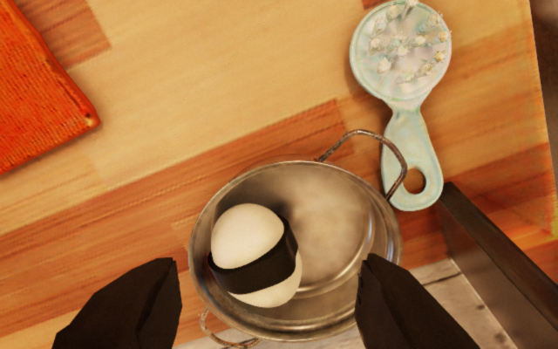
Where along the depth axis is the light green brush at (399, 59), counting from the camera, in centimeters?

14.4 centimeters

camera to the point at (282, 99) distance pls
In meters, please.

0.164 meters

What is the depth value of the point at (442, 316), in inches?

3.1 inches

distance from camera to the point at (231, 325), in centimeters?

17.2 centimeters

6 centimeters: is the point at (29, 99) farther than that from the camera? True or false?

True

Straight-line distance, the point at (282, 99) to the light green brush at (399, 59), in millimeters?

53 millimeters

